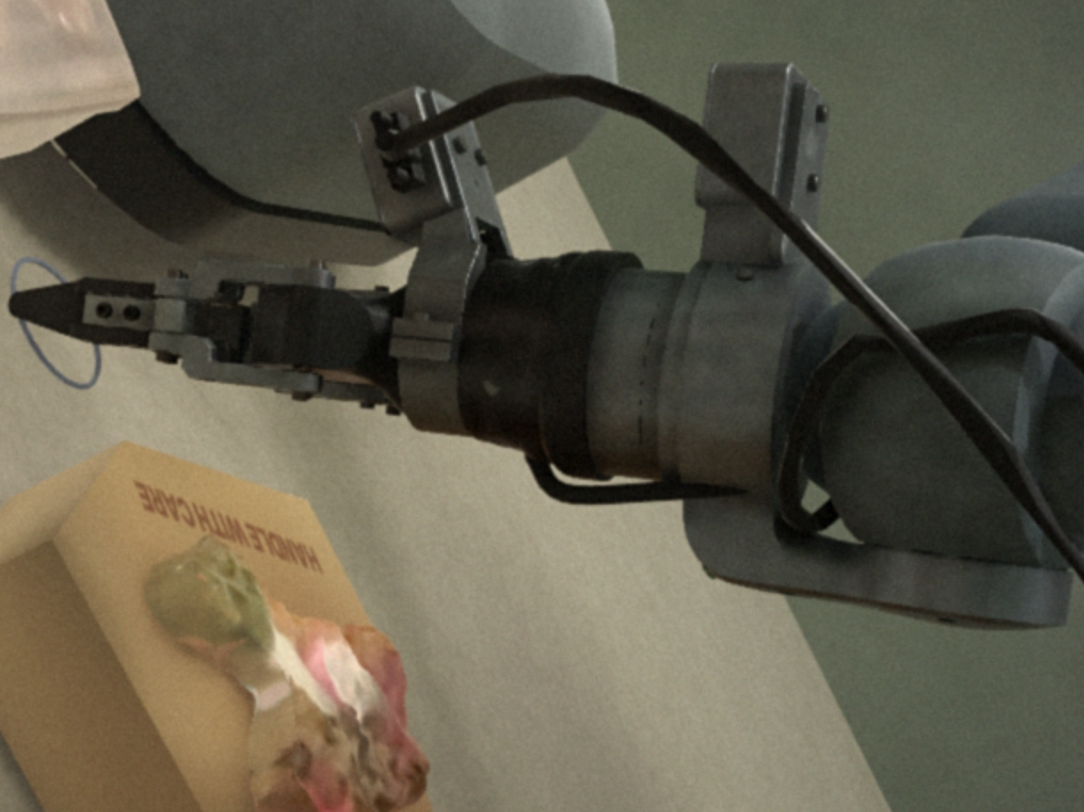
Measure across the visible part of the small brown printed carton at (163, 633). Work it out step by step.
True size ~ 15.4 cm
Edges: (72, 467), (248, 788)
Size in pixels = sqrt((248 - 72)**2 + (788 - 467)**2) = 366 px
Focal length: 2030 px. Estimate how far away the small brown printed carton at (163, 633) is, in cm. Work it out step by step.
Distance from the camera = focal length * true size / size in pixels = 2030 * 15.4 / 366 = 85.4 cm
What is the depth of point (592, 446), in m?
0.590
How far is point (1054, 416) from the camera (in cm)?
51.6
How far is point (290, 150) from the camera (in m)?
1.024
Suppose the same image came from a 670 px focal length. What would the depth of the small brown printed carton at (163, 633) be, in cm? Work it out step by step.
Distance from the camera = focal length * true size / size in pixels = 670 * 15.4 / 366 = 28.2 cm
